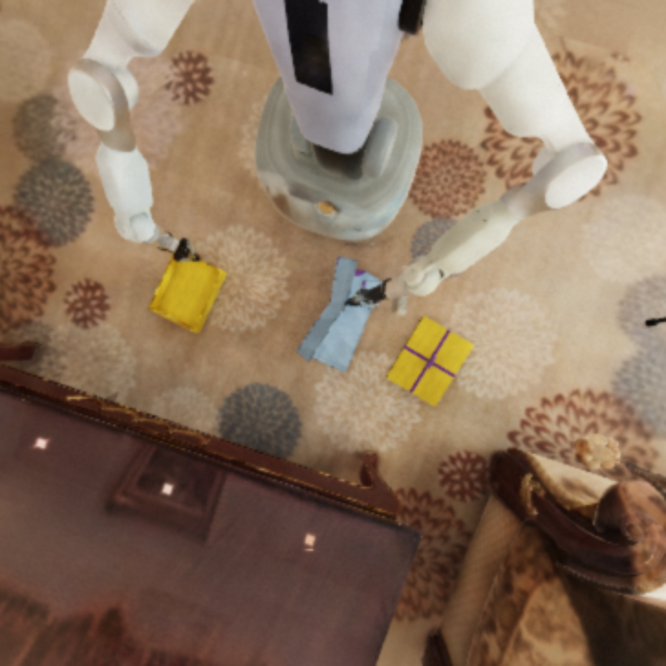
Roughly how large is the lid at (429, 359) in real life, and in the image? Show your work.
Real size ~ 29.9 cm
Endpoints: (410, 393), (448, 330)
Size in pixels = sqrt((448 - 410)**2 + (393 - 330)**2) = 74 px
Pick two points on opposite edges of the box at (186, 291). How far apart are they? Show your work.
Real size ~ 29.5 cm
Endpoints: (172, 321), (203, 259)
Size in pixels = sqrt((203 - 172)**2 + (321 - 259)**2) = 69 px
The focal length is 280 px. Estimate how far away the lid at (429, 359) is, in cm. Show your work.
Depth = focal length * real size / size in pixels = 280 * 29.9 / 74 = 113.1 cm
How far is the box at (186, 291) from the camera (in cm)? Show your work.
Depth = focal length * real size / size in pixels = 280 * 29.5 / 69 = 119.7 cm
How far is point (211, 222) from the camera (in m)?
1.184
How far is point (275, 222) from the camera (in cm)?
116.9
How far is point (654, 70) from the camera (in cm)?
106.3
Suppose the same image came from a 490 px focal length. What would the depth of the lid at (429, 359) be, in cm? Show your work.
Depth = focal length * real size / size in pixels = 490 * 29.9 / 74 = 198.0 cm
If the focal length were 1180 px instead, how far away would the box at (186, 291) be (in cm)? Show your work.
Depth = focal length * real size / size in pixels = 1180 * 29.5 / 69 = 504.5 cm
